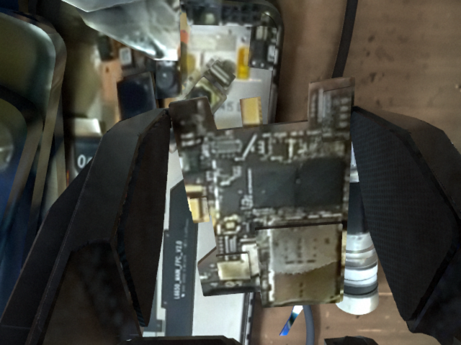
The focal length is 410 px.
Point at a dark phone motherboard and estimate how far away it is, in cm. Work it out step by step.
Pixel: (266, 198)
Endpoints: (190, 210), (349, 188)
Apparent span = sqrt((349 - 190)**2 + (210 - 188)**2) = 161 px
Physical span ~ 4.5 cm
Depth = focal length * physical span / apparent span = 410 * 4.5 / 161 = 11.5 cm
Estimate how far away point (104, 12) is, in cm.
11.9
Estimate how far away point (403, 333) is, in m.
0.18
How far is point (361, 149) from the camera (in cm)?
9.8
